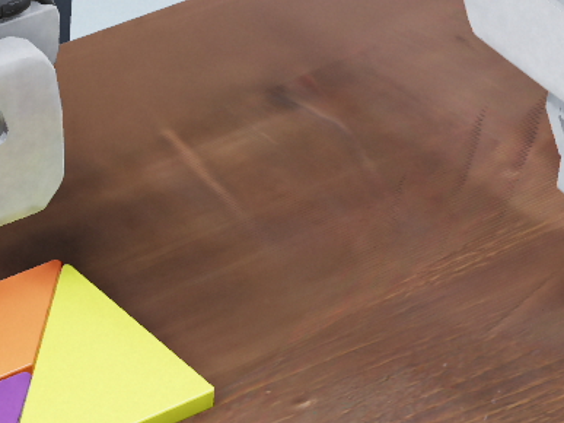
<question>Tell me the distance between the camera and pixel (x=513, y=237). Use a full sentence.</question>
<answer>The estimated depth of pixel (x=513, y=237) from the camera is 1.69 meters.</answer>
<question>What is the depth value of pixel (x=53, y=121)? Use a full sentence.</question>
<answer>From where the picture was taken, pixel (x=53, y=121) is about 1.56 meters away.</answer>
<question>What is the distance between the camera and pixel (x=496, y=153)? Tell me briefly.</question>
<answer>Pixel (x=496, y=153) sits 1.74 meters from the camera.</answer>
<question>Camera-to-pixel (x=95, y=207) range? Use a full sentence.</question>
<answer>The distance from the camera to pixel (x=95, y=207) comes out to 1.69 meters.</answer>
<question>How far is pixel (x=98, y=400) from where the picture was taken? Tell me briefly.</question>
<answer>By my estimate, pixel (x=98, y=400) is 1.58 meters from the camera.</answer>
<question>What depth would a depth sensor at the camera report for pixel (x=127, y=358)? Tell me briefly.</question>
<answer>The camera sees pixel (x=127, y=358) at a depth of 1.60 meters.</answer>
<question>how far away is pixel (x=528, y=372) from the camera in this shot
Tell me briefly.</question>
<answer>The camera is separated from pixel (x=528, y=372) by 1.62 meters.</answer>
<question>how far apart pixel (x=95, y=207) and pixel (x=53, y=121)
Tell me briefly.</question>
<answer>Going straight from pixel (x=95, y=207) to pixel (x=53, y=121) covers 0.13 meters.</answer>
